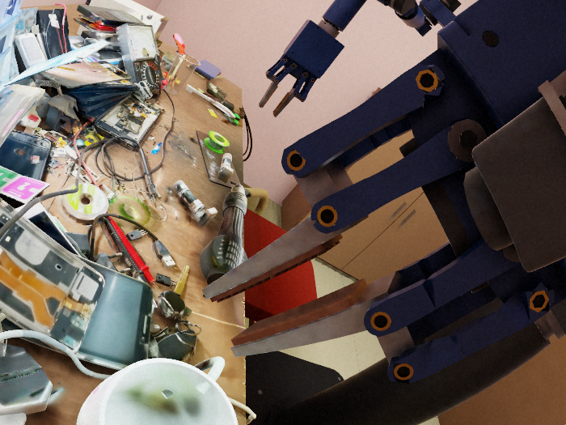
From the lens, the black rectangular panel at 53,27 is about 0.366 metres away.
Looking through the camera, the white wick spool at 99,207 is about 0.304 metres away.
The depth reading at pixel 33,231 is 0.195 metres.
